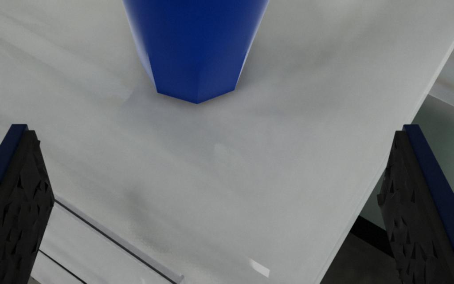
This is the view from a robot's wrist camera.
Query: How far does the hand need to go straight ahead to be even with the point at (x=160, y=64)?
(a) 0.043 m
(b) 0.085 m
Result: (b)
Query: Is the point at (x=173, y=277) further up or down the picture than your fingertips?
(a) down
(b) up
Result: (a)
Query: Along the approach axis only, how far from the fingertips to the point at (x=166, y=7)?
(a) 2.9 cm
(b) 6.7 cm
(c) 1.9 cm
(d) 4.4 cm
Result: (b)
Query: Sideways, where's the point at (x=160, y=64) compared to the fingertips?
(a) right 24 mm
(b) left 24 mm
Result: (b)
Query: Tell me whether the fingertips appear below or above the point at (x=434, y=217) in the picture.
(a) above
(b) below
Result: (a)
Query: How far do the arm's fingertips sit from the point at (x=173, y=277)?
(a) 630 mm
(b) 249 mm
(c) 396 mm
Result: (b)
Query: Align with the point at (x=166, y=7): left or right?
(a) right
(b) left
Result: (b)
